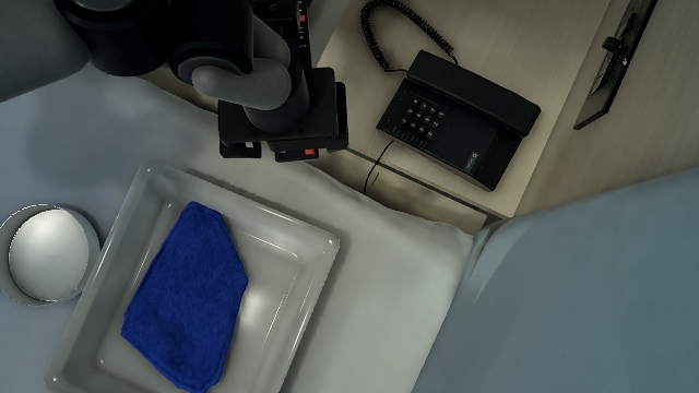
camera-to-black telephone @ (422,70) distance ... 78.2 centimetres
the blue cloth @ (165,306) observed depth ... 60.4 centimetres
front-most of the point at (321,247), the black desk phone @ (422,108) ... the point at (321,247)
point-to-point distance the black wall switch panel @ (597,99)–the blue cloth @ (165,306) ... 54.9 centimetres
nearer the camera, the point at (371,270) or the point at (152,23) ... the point at (152,23)
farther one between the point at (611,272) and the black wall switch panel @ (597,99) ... the black wall switch panel @ (597,99)
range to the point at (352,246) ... 62.4 centimetres
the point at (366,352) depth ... 60.8 centimetres
